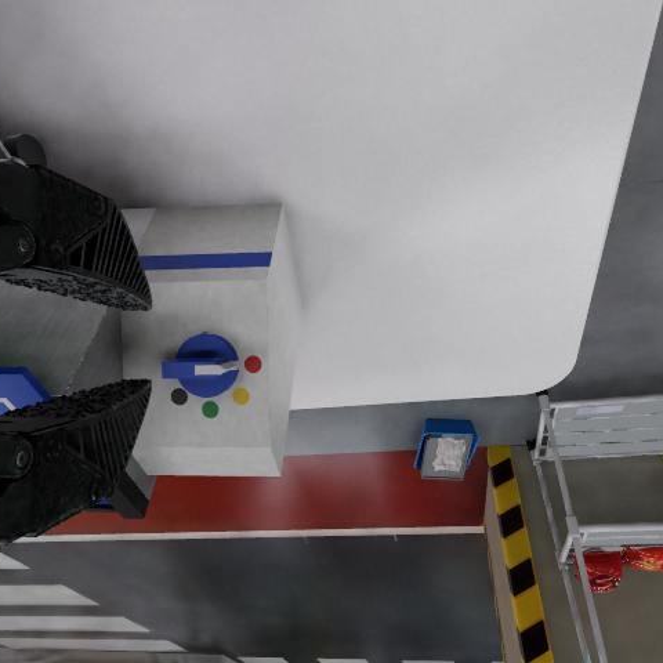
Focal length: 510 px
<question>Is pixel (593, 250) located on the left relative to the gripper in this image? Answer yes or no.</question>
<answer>no</answer>
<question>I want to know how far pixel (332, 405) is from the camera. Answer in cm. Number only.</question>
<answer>46.0</answer>
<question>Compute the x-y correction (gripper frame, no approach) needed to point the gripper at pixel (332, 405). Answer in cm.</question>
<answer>5.4 right / 5.9 down</answer>
